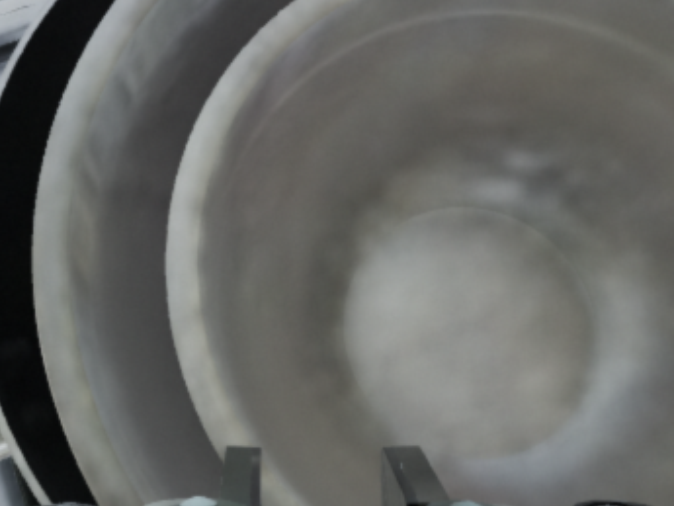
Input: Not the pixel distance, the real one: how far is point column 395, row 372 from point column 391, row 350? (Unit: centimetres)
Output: 0.7 cm
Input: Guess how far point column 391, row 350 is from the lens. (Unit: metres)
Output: 0.341 m
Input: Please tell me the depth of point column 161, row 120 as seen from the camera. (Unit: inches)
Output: 11.4 in
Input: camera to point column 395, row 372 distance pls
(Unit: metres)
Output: 0.339 m
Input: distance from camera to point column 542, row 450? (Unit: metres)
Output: 0.335 m
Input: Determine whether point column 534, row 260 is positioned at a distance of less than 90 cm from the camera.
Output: yep
